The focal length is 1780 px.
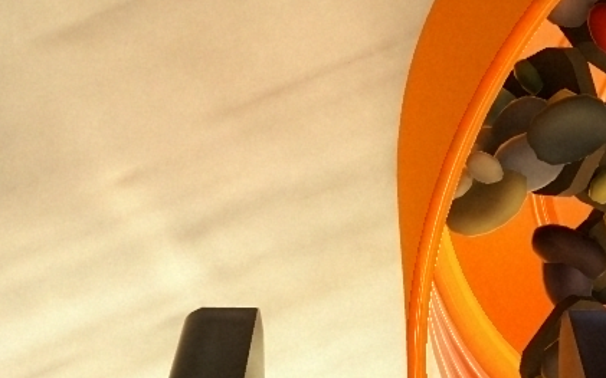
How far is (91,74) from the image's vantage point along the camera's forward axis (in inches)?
8.16

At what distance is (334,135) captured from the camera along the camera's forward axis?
21.6 centimetres

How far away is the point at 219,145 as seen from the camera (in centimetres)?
21.4

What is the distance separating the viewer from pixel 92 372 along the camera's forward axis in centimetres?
22.2

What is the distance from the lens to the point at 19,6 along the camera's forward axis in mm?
203

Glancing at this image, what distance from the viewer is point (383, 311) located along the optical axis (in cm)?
22.7

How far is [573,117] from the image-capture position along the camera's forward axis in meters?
0.196

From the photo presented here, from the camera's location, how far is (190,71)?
0.209 meters

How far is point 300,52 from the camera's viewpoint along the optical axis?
0.211m
